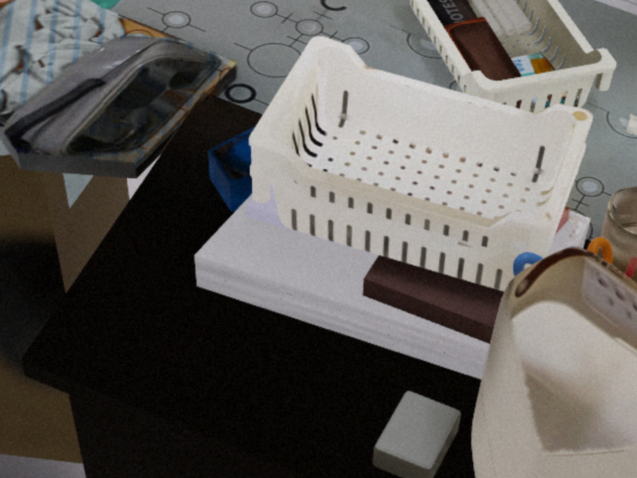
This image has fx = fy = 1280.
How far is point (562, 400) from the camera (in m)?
1.029
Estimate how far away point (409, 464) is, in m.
1.205
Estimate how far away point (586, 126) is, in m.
1.278
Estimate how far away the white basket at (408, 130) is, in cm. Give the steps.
Actual span ≈ 30.1 cm
Edges: (269, 104), (568, 187)
Span in the image = √((568 - 269)² + (187 - 104)²) = 310 px
Distance from the camera = focal length × actual span / span in the image = 1280 × 30.1 / 310 = 124.3 cm
